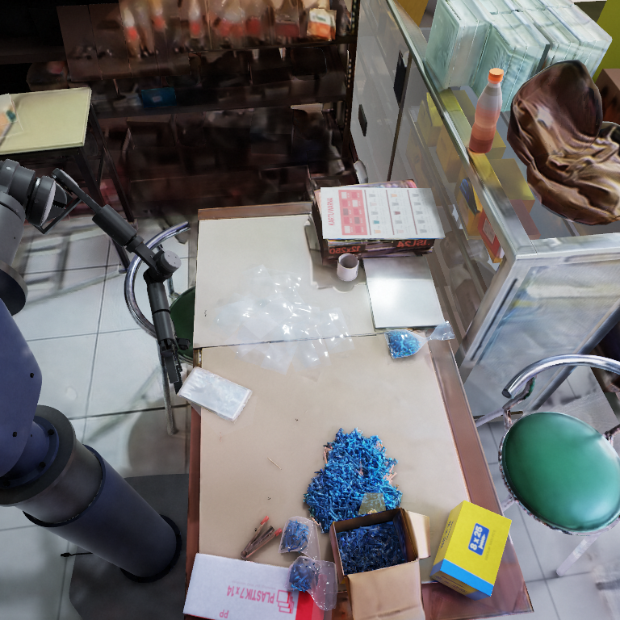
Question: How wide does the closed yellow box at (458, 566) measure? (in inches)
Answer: 4.9 inches.

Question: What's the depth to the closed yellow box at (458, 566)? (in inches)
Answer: 36.4 inches.

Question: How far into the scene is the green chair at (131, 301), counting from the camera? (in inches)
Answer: 57.4 inches.

